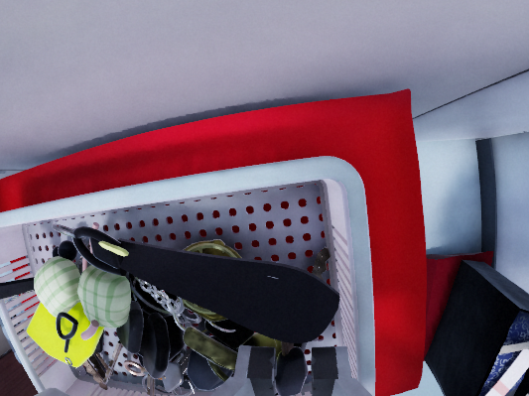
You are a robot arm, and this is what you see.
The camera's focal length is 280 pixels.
how far is the car keys at pixel (150,340) off the gripper centerline, left or right?
A: 7.7cm to the right B: 7.7cm to the left
B
To get my fingers lined up with the keychain at pixel (249,286), which way and how far do I move sideways? I need it in centimeters.
1.6cm to the left
What's the forward offset of the keychain at pixel (249,286) from the fingertips along the tool axis? I need it in centimeters.
0.7cm
From fingertips to the surface at (362,48), what's the distance?
A: 13.2cm B: 7.8cm C: 4.6cm
A
